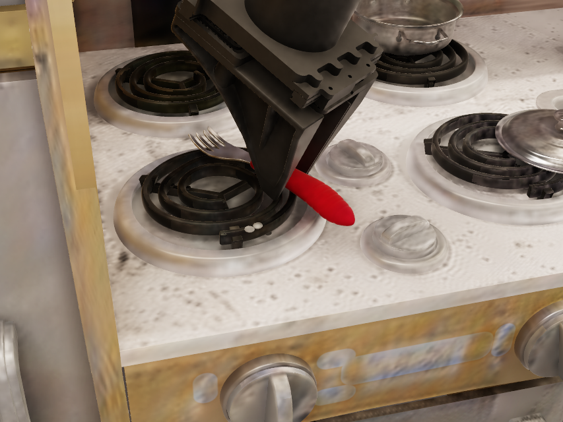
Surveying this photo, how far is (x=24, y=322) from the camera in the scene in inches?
15.13

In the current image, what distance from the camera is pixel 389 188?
0.537 m

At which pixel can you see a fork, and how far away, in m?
(334, 209), 0.475 m

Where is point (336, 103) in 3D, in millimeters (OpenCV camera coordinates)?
(30, -60, 435)

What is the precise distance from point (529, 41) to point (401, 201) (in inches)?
12.34

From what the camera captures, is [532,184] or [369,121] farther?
[369,121]

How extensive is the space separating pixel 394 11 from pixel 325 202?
0.322m

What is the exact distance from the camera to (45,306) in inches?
15.05

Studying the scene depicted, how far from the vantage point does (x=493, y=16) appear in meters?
0.797

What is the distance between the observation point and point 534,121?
561 millimetres

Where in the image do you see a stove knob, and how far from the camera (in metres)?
(366, 159), 0.537 metres

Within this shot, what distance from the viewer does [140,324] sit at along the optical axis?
424mm

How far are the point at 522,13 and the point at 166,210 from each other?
0.493 meters

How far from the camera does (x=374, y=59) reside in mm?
460

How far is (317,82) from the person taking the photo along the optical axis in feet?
1.349

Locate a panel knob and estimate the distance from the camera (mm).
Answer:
(558,345), 488 mm

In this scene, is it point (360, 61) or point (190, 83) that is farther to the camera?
point (190, 83)

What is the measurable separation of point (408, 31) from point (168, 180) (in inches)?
10.31

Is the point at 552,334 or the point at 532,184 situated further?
the point at 532,184

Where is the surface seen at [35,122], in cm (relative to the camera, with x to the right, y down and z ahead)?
(-10.2, -3.7, 32.7)

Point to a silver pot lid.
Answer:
(536,145)
